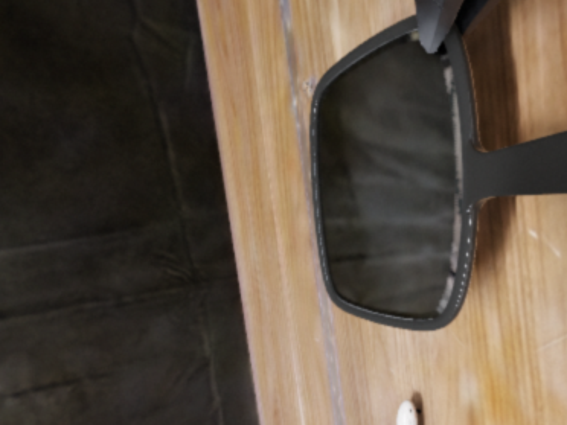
Weighing the spot at pixel [180, 232] against the black hand mirror seen at [380, 233] for camera distance, the nearer is the black hand mirror seen at [380, 233].
By my estimate, the spot at pixel [555, 146] is 166 mm from the camera.
Between the spot at pixel [110, 343] and the spot at pixel [52, 29], the one closer to the camera is the spot at pixel [110, 343].
The range from the camera to the spot at pixel [73, 223] is 580 mm.
In camera coordinates, the spot at pixel [320, 416] has a depth of 455 mm.
From the lens, the spot at pixel [554, 72] is about 228 mm away.
